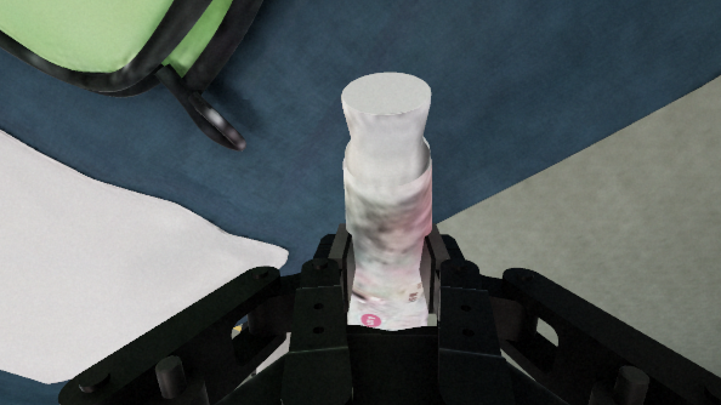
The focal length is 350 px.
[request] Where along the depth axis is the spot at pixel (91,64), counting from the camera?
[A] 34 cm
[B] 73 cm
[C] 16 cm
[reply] C
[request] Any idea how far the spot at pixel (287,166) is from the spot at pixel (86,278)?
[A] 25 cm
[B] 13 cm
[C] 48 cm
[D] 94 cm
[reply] A
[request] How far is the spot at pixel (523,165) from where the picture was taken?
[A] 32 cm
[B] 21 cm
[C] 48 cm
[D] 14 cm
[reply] B
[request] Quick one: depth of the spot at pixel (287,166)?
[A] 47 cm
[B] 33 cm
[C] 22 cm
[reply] C
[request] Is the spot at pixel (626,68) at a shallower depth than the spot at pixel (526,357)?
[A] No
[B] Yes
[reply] A
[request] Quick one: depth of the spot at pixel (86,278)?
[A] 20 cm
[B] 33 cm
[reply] B
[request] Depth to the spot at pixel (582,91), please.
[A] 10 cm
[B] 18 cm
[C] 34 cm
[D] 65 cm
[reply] B
